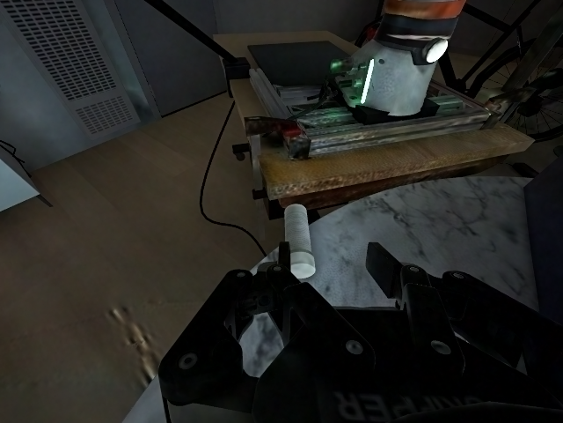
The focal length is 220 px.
Which of pixel (262, 326) and the white tube at (296, 217) is at the front, depth-wise?
=> Pixel (262, 326)
Relative to the camera, is pixel (197, 385) nearer than pixel (302, 168)?
=> Yes
Report the depth value at pixel (369, 304). In inches, please. Roughly is fine.
=> About 9 inches
Determine whether pixel (431, 199) is located at a distance greater than 20 inches from the camera.
=> No
At what distance from the camera does pixel (228, 310) appear, in inches? Roughly is fine.
=> About 3 inches
Is pixel (418, 117) in excess of 8.9 inches from the lens?
=> Yes
Q: distance between pixel (431, 199) and the white tube at (296, 217), in inches? Roughly is fine.
=> About 8 inches
